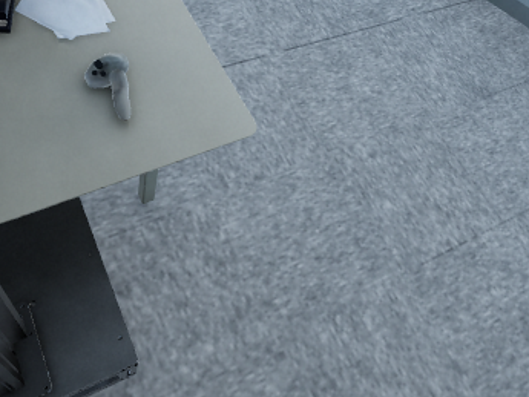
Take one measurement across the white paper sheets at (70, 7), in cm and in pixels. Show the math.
Actual span ~ 16.1 cm
Edges: (28, 16), (103, 1)
Apparent span = sqrt((103 - 28)**2 + (16 - 1)**2) = 76 px
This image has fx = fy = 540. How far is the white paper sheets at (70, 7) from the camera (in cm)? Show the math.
Distance = focal length * actual span / apparent span = 540 * 16.1 / 76 = 114.4 cm
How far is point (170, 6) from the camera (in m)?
1.207
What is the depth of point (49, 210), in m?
1.255
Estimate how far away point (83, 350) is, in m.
1.117
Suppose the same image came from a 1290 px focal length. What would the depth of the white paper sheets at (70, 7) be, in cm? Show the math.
Distance = focal length * actual span / apparent span = 1290 * 16.1 / 76 = 273.3 cm
